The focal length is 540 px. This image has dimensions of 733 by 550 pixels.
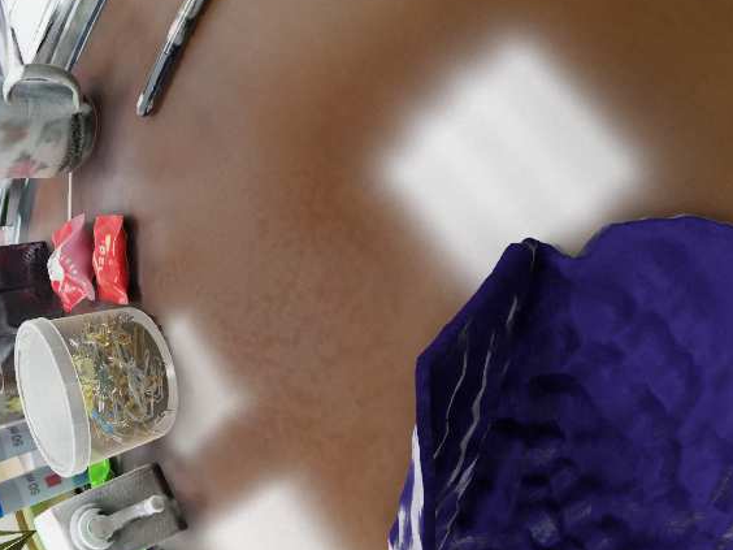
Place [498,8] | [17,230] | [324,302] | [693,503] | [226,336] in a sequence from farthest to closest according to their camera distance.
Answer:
[17,230] → [226,336] → [324,302] → [498,8] → [693,503]

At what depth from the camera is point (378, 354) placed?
22.7cm

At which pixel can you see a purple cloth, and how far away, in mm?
[625,516], 163 mm

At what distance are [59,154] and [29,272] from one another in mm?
133

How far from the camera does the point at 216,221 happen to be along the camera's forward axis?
281 mm

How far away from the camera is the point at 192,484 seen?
326 millimetres

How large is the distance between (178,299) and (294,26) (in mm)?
168

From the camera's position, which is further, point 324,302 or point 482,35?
point 324,302

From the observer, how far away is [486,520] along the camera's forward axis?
0.195 m

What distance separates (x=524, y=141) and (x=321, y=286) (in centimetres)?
11.0

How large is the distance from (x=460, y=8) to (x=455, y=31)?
1.0 cm

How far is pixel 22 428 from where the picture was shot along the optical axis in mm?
373

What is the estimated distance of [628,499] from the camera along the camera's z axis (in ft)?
0.529

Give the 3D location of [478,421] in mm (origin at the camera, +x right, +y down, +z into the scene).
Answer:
(40, 52, 182)

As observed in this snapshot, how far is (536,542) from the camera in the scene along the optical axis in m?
0.185

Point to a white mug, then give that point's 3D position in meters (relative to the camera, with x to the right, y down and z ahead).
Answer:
(42, 135), at (-0.218, -0.098, 0.312)

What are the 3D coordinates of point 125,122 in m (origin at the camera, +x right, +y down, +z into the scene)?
(-0.163, -0.105, 0.332)

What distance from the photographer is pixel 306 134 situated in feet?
0.787

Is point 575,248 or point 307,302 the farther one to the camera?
point 307,302
